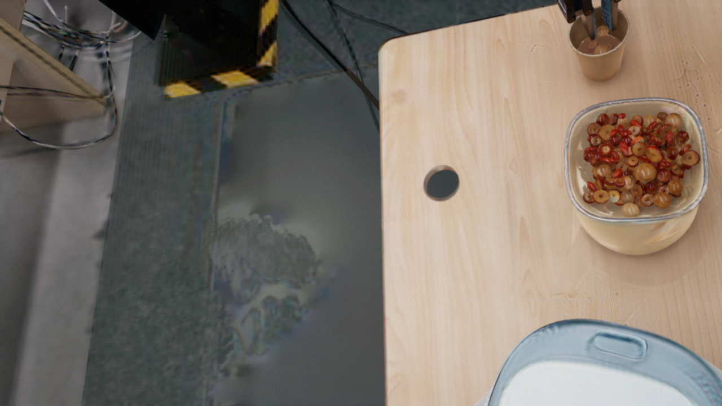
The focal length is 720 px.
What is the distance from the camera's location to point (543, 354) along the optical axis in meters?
0.616

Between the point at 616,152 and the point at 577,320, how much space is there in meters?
0.244

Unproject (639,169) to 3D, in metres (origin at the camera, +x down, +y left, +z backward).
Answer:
(-0.036, -0.297, -0.770)

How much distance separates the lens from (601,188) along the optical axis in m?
0.808

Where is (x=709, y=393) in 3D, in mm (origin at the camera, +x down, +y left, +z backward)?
(150, -274, -568)

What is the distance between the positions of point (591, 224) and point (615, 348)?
0.234 metres

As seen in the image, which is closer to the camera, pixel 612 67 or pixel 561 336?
pixel 561 336

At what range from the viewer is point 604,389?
1.935 ft

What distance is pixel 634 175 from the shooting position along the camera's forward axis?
0.784m

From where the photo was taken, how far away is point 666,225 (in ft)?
2.517

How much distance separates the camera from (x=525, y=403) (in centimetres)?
60.6

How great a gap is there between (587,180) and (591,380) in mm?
295

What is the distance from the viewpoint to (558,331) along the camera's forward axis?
62.4cm

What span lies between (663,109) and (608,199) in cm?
11.9

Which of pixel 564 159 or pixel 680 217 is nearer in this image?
pixel 680 217

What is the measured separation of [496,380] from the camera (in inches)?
24.83

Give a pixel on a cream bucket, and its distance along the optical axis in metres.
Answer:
(672, 231), 0.794 metres
